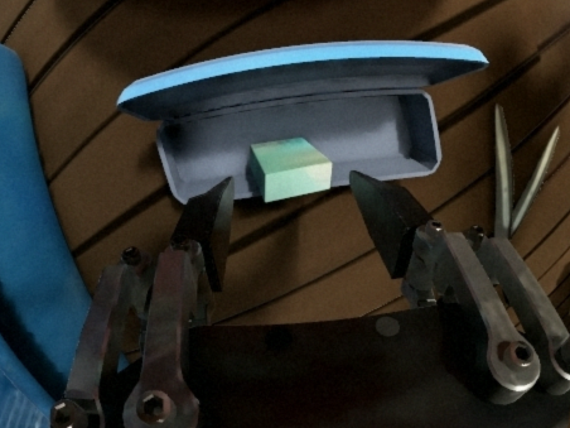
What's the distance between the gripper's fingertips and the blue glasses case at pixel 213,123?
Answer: 6.2 cm.
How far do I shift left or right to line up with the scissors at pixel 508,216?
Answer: Right: 19.4 cm.
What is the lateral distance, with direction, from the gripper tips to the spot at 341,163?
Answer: Right: 3.3 cm.
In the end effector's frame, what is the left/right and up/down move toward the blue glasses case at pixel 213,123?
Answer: Left: 4.2 cm / up: 1.8 cm.
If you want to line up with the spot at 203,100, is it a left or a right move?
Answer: Left.
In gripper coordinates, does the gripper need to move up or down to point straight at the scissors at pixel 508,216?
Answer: Down.
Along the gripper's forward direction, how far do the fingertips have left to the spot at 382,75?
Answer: 1.5 cm.
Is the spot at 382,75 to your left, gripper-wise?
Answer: Nope.
